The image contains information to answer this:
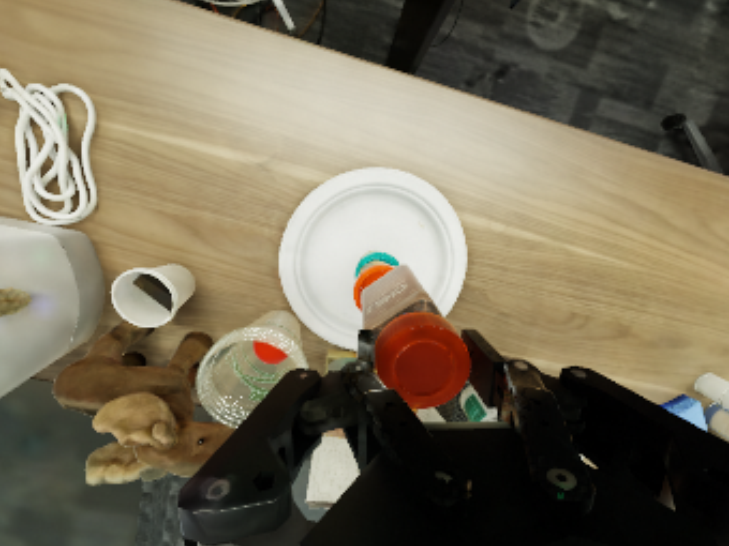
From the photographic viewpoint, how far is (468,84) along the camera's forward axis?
135.0 centimetres

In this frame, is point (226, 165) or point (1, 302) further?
point (226, 165)

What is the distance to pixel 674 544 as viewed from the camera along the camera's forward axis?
59 mm

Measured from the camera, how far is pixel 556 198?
1.292 feet

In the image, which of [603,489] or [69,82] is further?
[69,82]

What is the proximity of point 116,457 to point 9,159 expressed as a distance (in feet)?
1.094

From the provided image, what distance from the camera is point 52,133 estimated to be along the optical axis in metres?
0.323

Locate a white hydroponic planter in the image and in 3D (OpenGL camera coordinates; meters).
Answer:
(80, 296), at (-0.307, -0.028, -0.340)

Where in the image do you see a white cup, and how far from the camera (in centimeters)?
(144, 311), 34.7 centimeters

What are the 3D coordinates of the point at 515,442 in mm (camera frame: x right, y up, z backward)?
(41, -47, -85)

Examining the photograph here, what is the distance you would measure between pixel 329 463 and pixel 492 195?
1.184 feet

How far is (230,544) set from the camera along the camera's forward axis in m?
0.063

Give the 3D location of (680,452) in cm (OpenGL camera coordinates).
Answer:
(7.8, -4.5, -7.8)

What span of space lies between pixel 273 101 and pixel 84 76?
0.616ft

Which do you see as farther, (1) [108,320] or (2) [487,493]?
(1) [108,320]

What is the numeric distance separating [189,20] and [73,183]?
0.209 m

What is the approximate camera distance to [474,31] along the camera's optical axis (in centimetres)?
131.0

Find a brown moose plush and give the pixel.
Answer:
(159, 403)

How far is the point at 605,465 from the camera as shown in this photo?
102mm

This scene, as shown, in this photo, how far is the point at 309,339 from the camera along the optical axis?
414 mm
